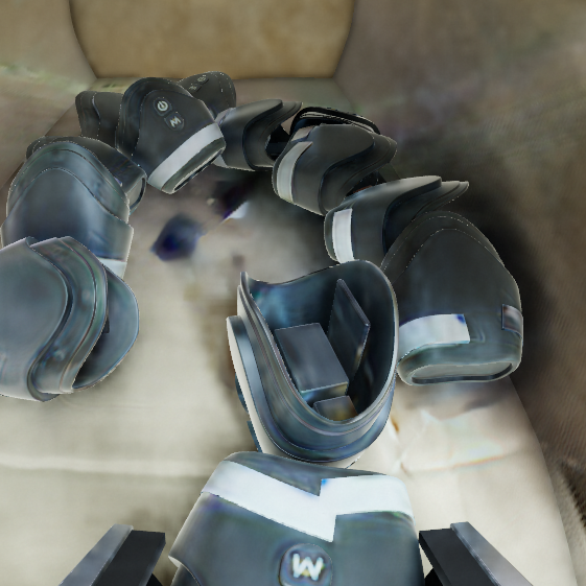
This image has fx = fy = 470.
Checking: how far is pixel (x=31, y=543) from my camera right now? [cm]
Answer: 10.9 cm
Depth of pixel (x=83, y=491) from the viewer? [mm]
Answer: 125 mm
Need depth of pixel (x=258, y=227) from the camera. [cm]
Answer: 23.5 cm
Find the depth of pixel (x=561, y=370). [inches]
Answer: 5.5 in
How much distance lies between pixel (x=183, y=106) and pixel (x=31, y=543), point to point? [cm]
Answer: 21.4 cm
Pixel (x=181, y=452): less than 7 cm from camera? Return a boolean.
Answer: false
